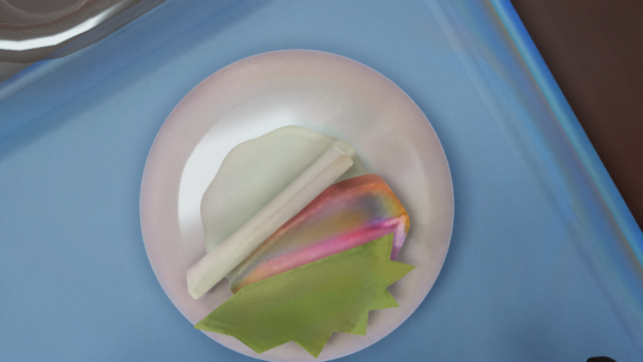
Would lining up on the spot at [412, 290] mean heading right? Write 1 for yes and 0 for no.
1
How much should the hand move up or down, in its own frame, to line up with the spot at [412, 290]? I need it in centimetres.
Down: 1.3 centimetres.
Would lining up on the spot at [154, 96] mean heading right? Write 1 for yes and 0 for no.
0
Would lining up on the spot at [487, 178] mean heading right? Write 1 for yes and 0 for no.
1
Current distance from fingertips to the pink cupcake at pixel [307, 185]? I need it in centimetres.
~4.3 centimetres.
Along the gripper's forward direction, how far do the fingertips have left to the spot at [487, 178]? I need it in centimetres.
~8.3 centimetres.
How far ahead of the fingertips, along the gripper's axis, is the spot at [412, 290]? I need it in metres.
~0.042 metres.
